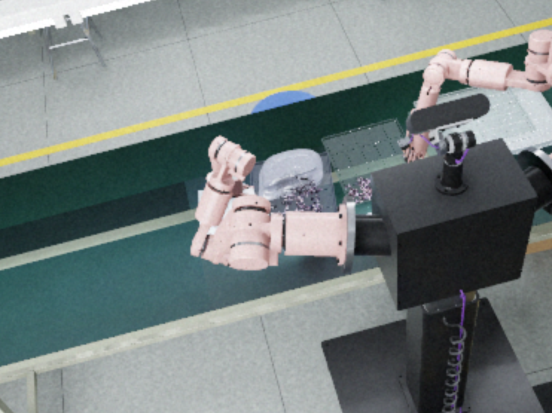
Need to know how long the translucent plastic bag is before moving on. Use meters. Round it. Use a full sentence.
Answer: At full length, the translucent plastic bag measures close to 0.2 meters.
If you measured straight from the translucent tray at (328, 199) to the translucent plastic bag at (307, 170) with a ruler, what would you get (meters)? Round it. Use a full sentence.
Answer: distance from the translucent tray at (328, 199) to the translucent plastic bag at (307, 170) is roughly 0.1 meters
